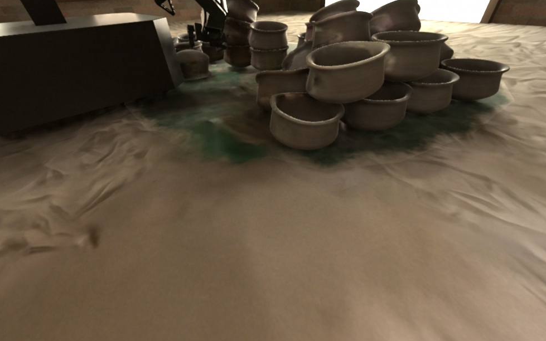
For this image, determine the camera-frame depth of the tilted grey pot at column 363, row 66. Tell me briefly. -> Roughly 18.2 inches from the viewpoint.
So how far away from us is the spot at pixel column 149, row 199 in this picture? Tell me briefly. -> Somewhere near 18.3 inches.
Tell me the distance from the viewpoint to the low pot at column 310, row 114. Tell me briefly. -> About 26.0 inches.
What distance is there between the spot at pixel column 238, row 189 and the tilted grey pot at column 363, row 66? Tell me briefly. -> Estimated: 14.4 inches.
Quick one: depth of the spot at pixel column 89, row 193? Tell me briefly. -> Estimated at 19.0 inches.
